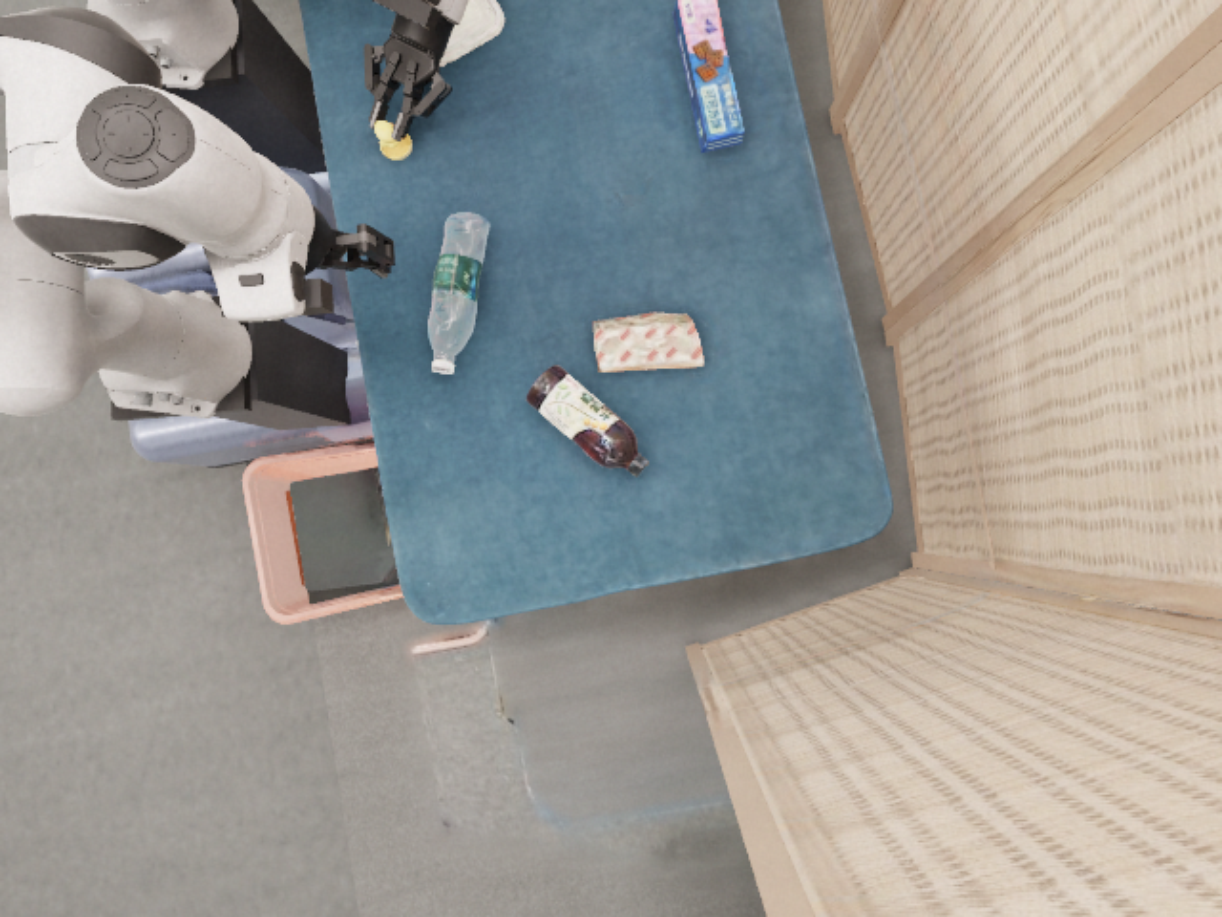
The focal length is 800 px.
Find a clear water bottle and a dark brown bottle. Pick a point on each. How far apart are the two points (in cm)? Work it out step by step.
Clear water bottle: pixel (447, 298), depth ≈ 110.0 cm
Dark brown bottle: pixel (577, 413), depth ≈ 107.4 cm
Gap across the image ≈ 24.1 cm
Depth gap = 110.0 − 107.4 = 2.6 cm
Total distance = √(gap across the image² + depth gap²) = √(24.1² + 2.6²) = 24.2 cm
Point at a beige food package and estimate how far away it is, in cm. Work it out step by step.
Position in the image: (648, 342)
Opposite edges: (594, 344), (698, 339)
Size in the image = √((698 − 594)² + (344 − 339)²) = 104 px
Physical size ≈ 14.7 cm
Distance = focal length × physical size / size in the image = 800 × 14.7 / 104 = 113.1 cm
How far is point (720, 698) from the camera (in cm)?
126.7
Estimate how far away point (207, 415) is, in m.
1.157
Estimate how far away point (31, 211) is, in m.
0.556
